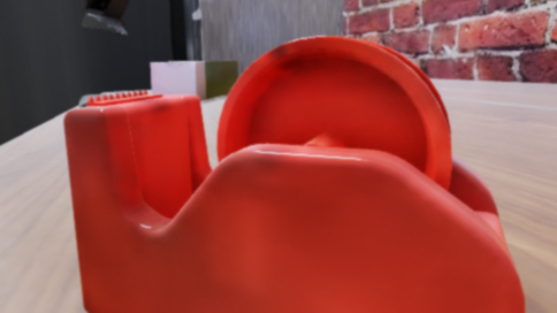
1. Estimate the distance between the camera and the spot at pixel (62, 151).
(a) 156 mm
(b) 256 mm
(b)
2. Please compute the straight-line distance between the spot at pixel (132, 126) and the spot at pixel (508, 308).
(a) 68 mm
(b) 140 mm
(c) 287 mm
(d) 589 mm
(a)
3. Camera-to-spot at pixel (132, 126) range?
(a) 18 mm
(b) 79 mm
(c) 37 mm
(b)
